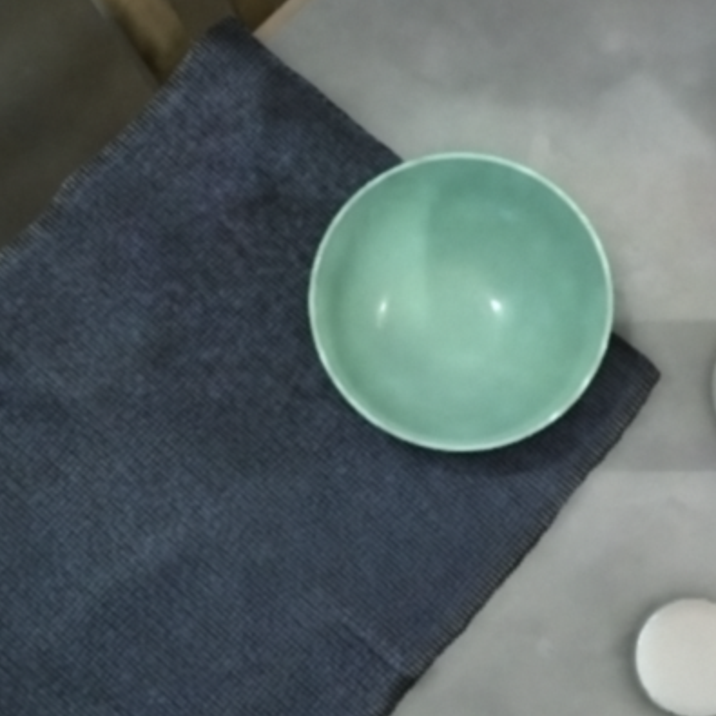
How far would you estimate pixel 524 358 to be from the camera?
0.662m

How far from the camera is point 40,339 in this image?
682 millimetres

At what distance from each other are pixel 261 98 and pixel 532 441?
0.246 metres

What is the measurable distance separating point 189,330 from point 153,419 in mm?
53

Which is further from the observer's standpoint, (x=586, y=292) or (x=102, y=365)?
(x=102, y=365)

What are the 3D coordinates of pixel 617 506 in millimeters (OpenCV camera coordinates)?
(141, 81, 662)

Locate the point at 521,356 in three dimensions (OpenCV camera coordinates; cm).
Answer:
(8.8, -0.1, 66.4)

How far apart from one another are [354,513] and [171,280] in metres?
0.164

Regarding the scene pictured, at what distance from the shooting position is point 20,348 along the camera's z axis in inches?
26.68

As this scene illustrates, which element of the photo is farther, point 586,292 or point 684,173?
point 684,173

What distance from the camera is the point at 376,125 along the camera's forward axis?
701mm

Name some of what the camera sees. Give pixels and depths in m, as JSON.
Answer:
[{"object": "mint-green bowl", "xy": [432, 339], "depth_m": 0.673}]

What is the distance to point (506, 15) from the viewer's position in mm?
709

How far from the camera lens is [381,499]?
663 mm

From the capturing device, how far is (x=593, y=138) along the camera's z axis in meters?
0.695

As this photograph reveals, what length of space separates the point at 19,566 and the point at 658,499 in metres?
0.348

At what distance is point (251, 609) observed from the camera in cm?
65.6
